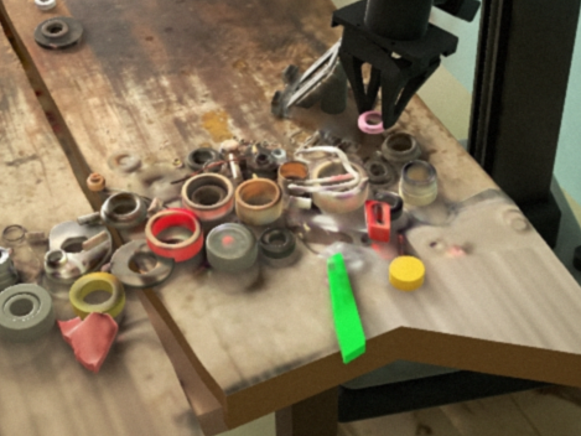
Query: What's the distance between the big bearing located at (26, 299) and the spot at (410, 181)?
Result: Around 0.37 m
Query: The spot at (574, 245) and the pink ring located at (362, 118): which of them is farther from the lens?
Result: The spot at (574, 245)
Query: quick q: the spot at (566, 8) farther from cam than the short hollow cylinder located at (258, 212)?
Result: Yes
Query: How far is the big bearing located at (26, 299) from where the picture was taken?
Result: Around 1.15 m
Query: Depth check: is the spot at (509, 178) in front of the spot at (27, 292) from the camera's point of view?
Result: No
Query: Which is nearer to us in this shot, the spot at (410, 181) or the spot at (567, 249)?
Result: The spot at (410, 181)
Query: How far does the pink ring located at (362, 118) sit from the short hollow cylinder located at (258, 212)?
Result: Around 0.13 m
